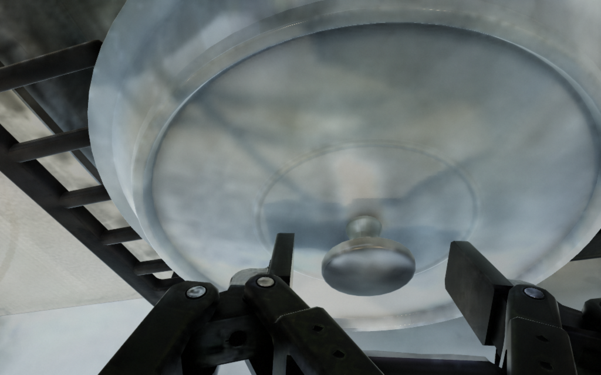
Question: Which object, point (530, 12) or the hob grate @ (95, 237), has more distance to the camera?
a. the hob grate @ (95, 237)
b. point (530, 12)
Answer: a

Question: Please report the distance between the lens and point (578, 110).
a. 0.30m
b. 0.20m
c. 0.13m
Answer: c

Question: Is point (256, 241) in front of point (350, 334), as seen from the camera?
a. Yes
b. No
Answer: a

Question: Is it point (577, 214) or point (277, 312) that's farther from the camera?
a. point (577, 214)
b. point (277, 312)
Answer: a

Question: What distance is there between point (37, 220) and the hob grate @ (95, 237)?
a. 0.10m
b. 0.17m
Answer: a

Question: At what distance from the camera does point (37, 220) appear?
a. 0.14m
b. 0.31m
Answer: b

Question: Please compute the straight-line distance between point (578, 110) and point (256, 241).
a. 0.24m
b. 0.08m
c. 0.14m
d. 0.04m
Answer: c

